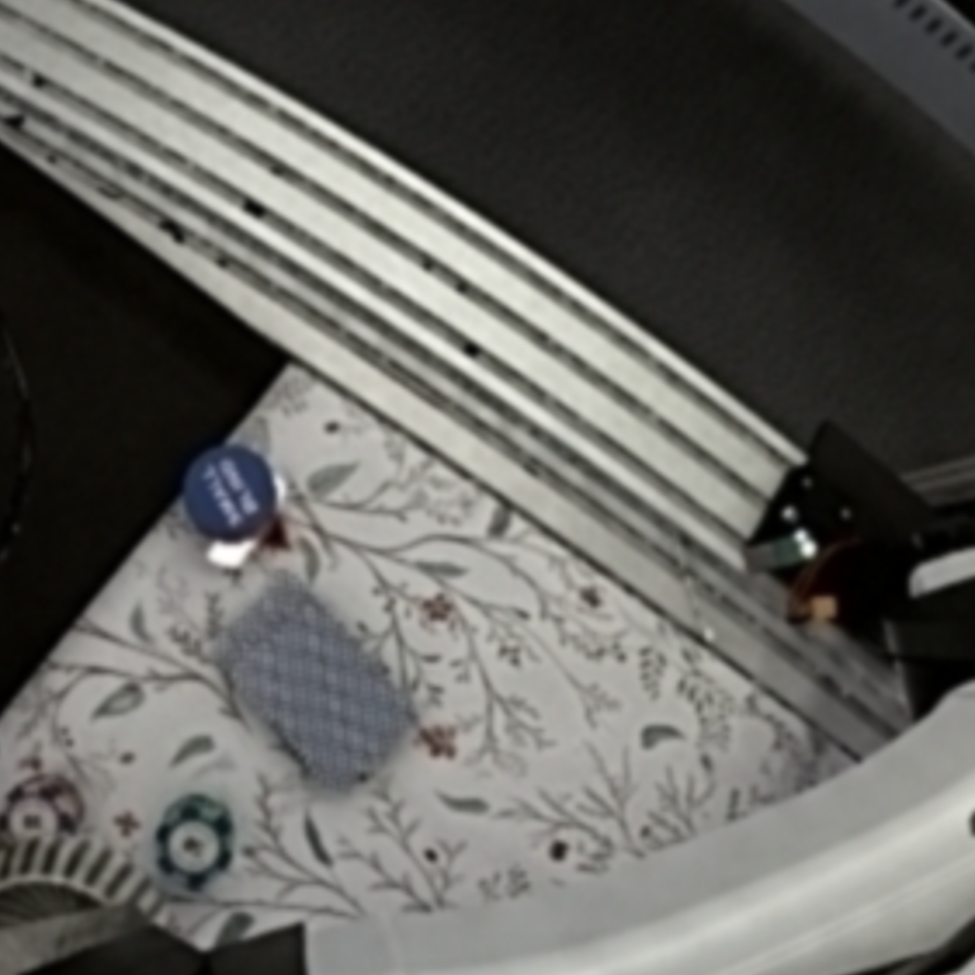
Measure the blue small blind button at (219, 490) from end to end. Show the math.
Physical span ≈ 5.0 cm
Edge pixels: (183, 490), (277, 490)
Apparent span = 277 - 183 = 94 px
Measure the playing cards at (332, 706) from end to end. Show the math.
Physical span ≈ 8.9 cm
Edge pixels: (271, 636), (377, 757)
Apparent span = √((377 - 271)² + (757 - 636)²) = 161 px
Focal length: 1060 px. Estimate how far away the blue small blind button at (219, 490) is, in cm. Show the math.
Depth = focal length · physical span / apparent span = 1060 · 5.0 / 94 = 56.4 cm
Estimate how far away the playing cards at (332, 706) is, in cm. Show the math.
Depth = focal length · physical span / apparent span = 1060 · 8.9 / 161 = 58.6 cm
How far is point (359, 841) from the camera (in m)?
0.59
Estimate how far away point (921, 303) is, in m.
1.47
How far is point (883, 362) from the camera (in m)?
1.46
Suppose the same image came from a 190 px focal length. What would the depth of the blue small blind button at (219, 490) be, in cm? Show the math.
Depth = focal length · physical span / apparent span = 190 · 5.0 / 94 = 10.1 cm
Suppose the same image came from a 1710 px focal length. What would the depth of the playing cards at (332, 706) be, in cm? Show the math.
Depth = focal length · physical span / apparent span = 1710 · 8.9 / 161 = 94.5 cm
